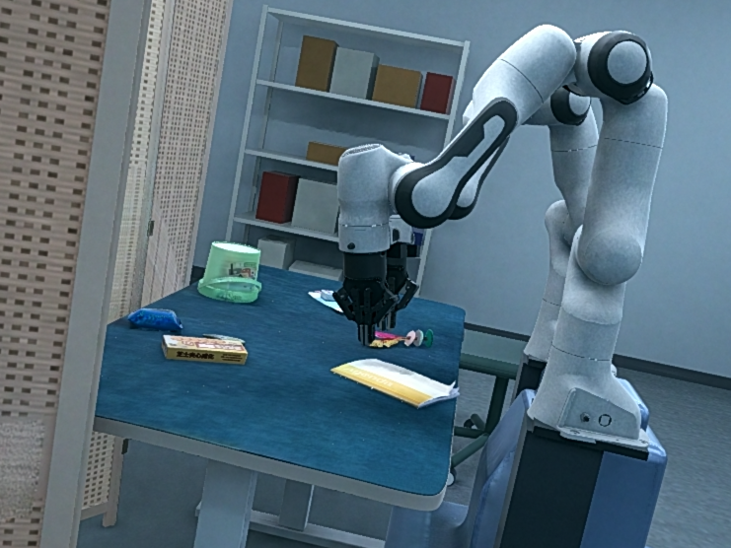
Question: The yellow food box seen at [225, 351] to the booklet seen at [381, 377], how far? A rough figure will do.
Answer: 0.3 metres

Question: Can you tell how far the green upturned bucket seen at [232, 282] is from the camera? A rough figure will do.
Answer: 2.1 metres

Question: Is the surface at [459, 329] more distant from the camera than 5 metres? Reply YES or NO.
Answer: NO

Question: Is the surface at [36, 542] in excess of 2 metres from the lens? Reply YES or NO.
Answer: NO

Question: What is the direct line distance between the green upturned bucket seen at [232, 282] and the surface at [387, 239]? A rough figure will do.
Answer: 0.7 metres

